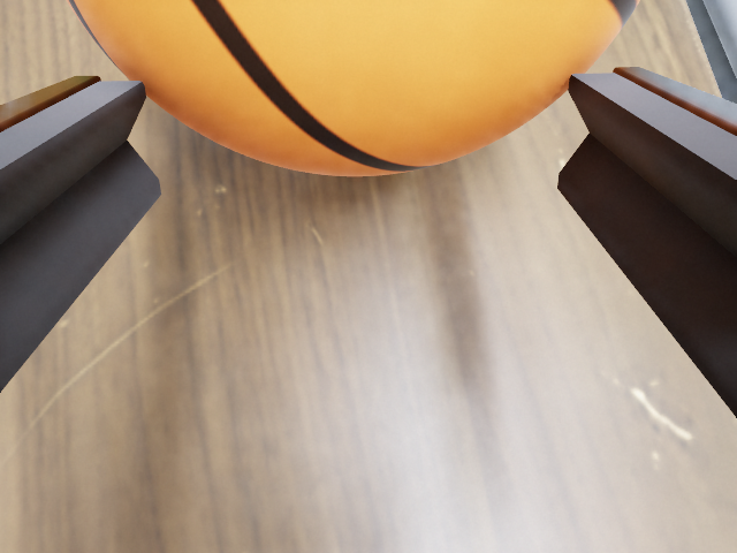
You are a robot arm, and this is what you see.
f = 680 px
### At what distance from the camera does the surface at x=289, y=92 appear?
It's roughly 3.9 inches from the lens.

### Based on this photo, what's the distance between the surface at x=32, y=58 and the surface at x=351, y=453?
~7.1 inches

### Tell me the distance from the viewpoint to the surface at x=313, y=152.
Roughly 4.5 inches.

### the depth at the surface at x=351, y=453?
About 7.9 inches.

